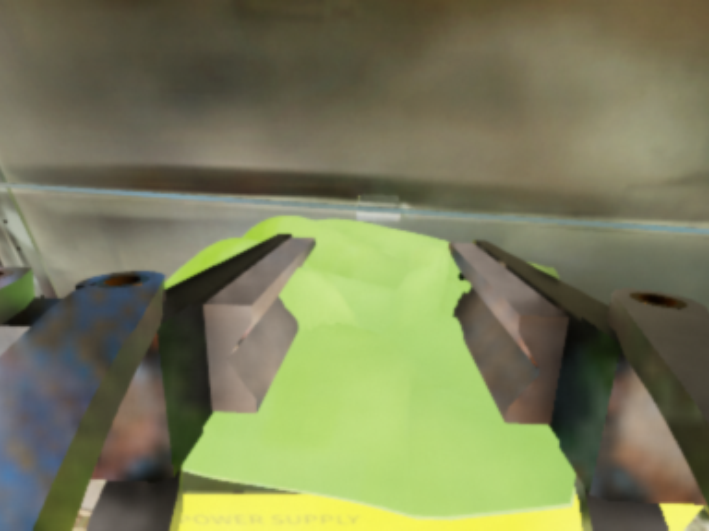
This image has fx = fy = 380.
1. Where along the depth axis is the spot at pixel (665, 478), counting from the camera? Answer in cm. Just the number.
4.7
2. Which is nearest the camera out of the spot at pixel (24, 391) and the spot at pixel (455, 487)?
spot at pixel (24, 391)
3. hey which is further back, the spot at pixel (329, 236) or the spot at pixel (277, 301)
spot at pixel (329, 236)
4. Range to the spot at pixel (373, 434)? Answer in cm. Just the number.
8.5
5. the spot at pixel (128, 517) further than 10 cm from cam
No
